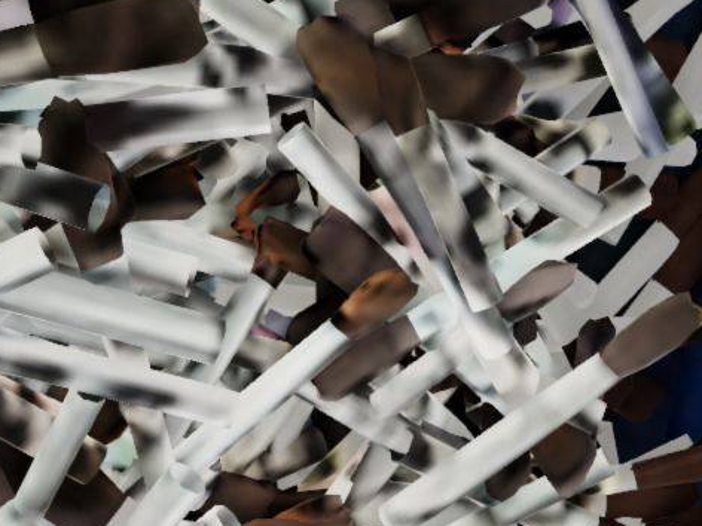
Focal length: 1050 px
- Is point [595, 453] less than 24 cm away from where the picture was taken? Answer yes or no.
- yes
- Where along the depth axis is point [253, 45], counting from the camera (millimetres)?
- 87 mm
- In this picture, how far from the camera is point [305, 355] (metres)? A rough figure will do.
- 0.09 m
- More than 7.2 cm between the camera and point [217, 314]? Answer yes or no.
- yes
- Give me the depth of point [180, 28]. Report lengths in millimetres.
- 71 mm
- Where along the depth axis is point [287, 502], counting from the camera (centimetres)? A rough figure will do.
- 11 cm
